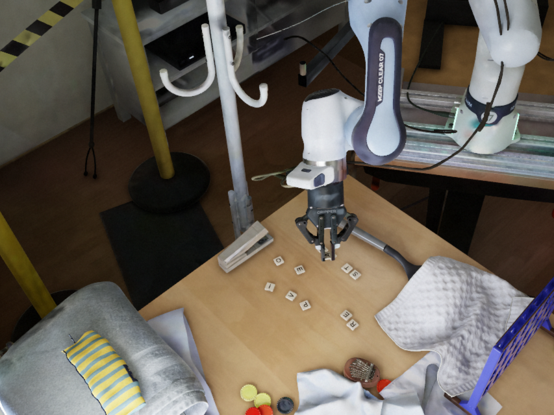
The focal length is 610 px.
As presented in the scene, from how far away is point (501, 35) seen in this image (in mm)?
1230

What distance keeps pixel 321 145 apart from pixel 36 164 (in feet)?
6.306

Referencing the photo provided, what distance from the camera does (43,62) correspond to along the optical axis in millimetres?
2581

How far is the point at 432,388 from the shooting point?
1156 millimetres

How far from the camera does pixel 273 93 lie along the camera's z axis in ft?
9.698

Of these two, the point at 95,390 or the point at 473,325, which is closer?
the point at 95,390

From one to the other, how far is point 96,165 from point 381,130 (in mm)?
1871

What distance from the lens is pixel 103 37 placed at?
2495 millimetres

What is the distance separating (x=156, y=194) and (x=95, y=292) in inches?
49.79

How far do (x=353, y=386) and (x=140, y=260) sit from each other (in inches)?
53.44

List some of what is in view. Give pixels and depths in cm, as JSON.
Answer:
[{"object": "coat stand", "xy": [238, 205], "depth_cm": 183.1}, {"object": "stapler", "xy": [232, 258], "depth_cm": 133.9}, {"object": "blue gameboard", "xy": [522, 335], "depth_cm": 103.2}]

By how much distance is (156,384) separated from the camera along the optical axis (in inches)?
42.50

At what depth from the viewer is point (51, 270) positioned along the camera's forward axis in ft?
7.577

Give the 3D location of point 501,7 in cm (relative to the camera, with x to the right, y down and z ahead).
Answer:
(45.0, -40.1, 122.3)

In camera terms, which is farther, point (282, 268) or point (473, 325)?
point (282, 268)

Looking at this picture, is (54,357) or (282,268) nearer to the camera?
(54,357)

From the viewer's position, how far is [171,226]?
2.421m

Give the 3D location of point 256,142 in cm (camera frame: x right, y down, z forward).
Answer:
(-9.1, -29.4, 272.9)
